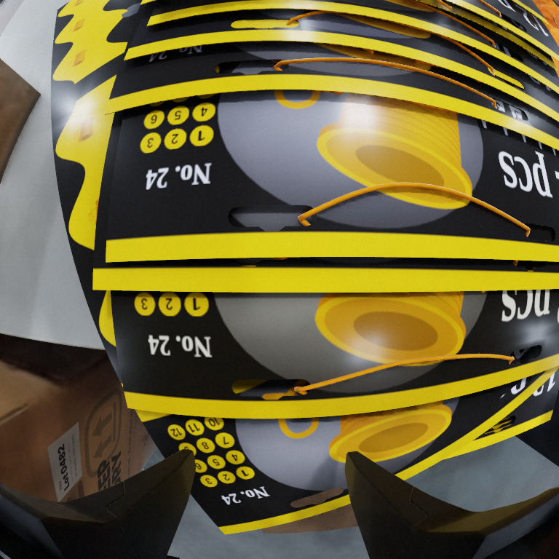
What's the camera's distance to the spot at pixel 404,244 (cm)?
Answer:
approx. 8.2 cm
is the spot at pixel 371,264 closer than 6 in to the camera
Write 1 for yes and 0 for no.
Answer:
1
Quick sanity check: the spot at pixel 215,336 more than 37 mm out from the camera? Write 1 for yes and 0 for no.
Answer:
1
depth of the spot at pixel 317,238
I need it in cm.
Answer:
approx. 8.2 cm
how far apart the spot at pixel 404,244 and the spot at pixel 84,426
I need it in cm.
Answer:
approx. 46.0 cm
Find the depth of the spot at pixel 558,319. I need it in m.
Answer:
approx. 0.089 m
